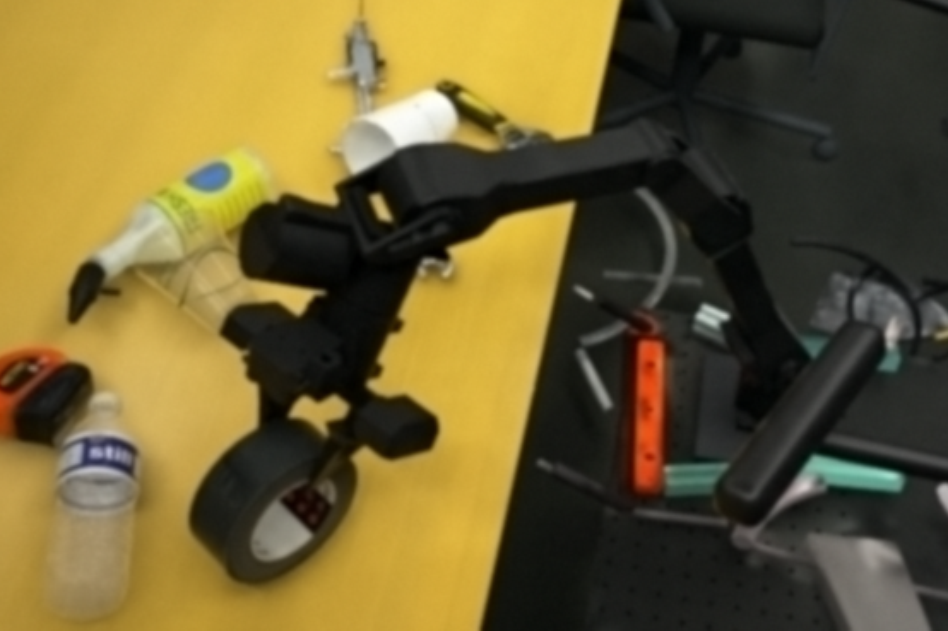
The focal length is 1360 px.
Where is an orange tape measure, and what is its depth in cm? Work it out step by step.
Position in the image: (33, 392)
Endpoints: (7, 435), (54, 349)
Size in the image = √((54 - 7)² + (435 - 349)²) = 98 px
Real size ≈ 8.2 cm
Depth = focal length · real size / size in the image = 1360 · 8.2 / 98 = 113.8 cm
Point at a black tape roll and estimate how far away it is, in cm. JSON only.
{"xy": [255, 510], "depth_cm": 102.0}
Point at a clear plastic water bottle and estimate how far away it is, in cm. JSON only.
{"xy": [98, 582], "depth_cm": 102.0}
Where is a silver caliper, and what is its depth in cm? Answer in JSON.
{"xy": [360, 67], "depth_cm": 155.8}
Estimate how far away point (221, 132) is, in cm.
147.1
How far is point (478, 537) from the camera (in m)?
1.148
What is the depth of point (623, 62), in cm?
269.6
